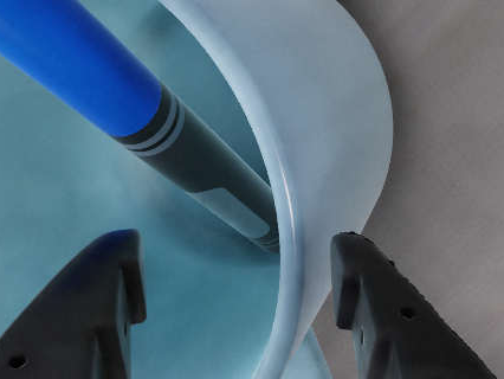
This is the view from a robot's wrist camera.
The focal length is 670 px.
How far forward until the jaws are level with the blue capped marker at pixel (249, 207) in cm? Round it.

6 centimeters

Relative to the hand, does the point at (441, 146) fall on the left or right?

Right

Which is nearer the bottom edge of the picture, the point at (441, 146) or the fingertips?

The fingertips

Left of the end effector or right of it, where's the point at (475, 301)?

Right

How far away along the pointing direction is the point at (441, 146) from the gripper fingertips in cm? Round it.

9 centimeters

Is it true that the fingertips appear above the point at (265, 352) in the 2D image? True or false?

True

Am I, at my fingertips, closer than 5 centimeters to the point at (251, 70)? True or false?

True

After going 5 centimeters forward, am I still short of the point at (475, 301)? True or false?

True

